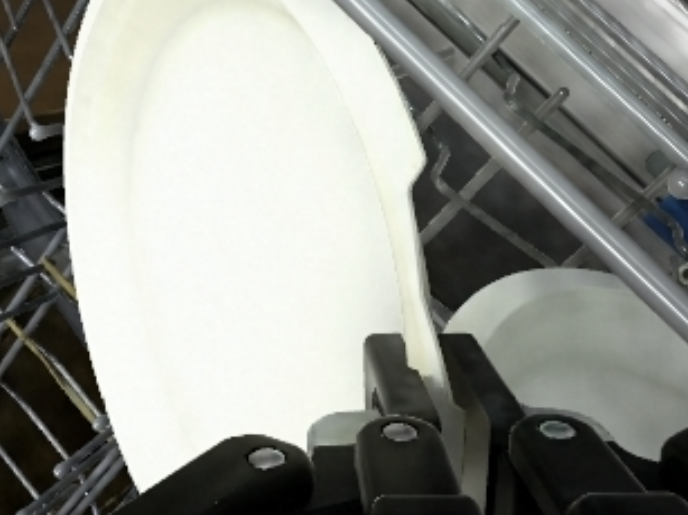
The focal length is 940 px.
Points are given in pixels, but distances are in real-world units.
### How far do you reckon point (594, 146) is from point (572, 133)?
1.9 cm

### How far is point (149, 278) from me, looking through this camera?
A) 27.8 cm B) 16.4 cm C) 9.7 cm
A)

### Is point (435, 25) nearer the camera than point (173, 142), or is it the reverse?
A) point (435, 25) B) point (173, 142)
B)

